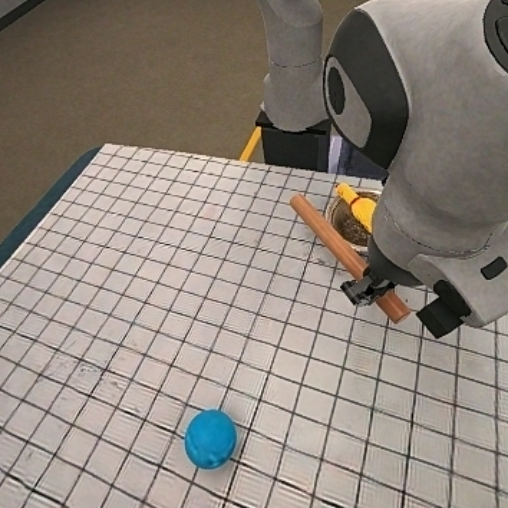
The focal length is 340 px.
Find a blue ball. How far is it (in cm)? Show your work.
Pixel: (214, 447)
Edge pixels: (185, 439), (236, 439)
Span in pixels = 236 − 185 = 51 px
True span ≈ 6.0 cm
Distance = focal length × true span ÷ span in pixels = 340 × 6.0 ÷ 51 = 40.0 cm
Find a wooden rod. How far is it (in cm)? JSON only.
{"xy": [304, 211], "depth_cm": 51.4}
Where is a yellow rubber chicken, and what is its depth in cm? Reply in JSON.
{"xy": [365, 217], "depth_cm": 53.0}
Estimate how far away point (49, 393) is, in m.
0.497
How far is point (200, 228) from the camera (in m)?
0.644
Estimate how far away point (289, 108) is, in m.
0.735
